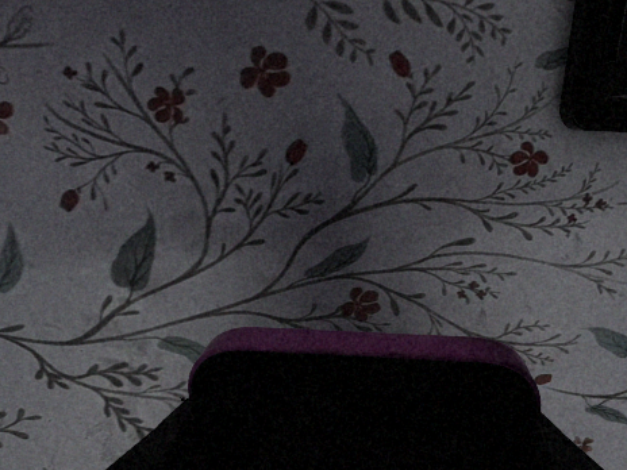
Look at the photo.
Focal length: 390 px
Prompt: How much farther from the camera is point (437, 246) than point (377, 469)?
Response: 71 mm

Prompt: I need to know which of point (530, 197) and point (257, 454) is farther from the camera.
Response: point (530, 197)

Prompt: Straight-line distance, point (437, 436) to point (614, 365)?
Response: 145 mm

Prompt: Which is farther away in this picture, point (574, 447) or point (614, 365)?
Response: point (614, 365)

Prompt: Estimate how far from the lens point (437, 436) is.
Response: 78 mm

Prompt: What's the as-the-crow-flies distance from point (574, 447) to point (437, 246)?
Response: 91 mm

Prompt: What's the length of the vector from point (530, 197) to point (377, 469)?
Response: 118 mm

